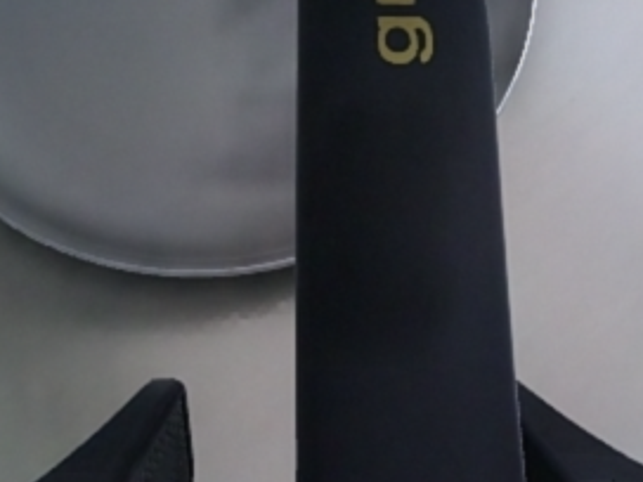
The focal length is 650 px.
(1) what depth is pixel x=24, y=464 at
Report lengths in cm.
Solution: 17.9 cm
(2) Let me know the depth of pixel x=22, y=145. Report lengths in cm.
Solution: 20.4 cm
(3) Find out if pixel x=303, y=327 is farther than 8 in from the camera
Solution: No
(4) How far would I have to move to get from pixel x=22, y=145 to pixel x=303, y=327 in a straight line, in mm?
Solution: 150 mm
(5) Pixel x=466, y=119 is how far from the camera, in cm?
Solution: 9.5 cm
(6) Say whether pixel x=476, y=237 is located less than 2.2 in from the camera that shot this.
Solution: No
